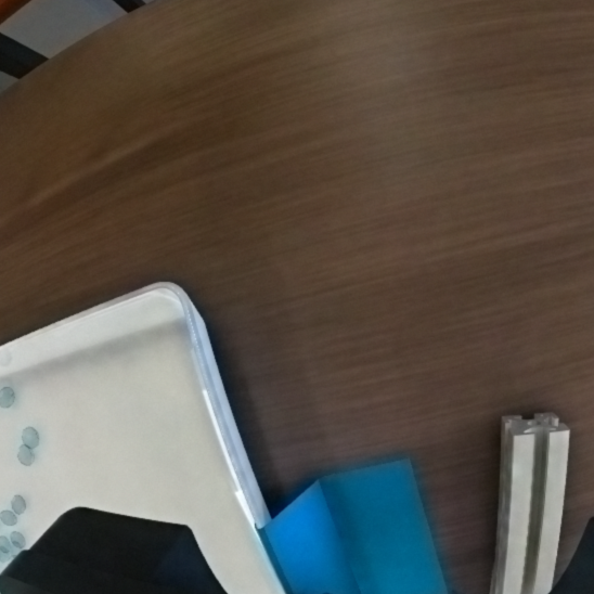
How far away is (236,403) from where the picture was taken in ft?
0.55

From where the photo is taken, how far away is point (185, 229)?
169mm

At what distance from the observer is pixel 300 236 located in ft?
0.52

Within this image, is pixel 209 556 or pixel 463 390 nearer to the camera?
pixel 463 390

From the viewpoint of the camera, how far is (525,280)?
0.457 ft

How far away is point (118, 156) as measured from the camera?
0.18 metres

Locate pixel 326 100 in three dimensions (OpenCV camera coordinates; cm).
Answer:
(0.9, -7.2, 15.3)

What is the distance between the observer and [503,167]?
0.14 metres

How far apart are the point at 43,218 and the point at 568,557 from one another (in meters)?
0.28

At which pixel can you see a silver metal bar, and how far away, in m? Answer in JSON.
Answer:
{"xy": [527, 575], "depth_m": 0.128}

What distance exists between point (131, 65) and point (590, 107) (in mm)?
190

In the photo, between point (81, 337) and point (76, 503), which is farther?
point (76, 503)

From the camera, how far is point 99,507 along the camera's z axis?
189mm

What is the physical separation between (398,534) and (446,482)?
3.0 cm

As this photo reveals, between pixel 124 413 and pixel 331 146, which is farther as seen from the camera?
pixel 124 413

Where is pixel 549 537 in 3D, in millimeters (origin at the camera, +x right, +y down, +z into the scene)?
(83, 84, 120)

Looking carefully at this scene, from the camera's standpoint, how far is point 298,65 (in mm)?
155

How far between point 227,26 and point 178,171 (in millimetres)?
64
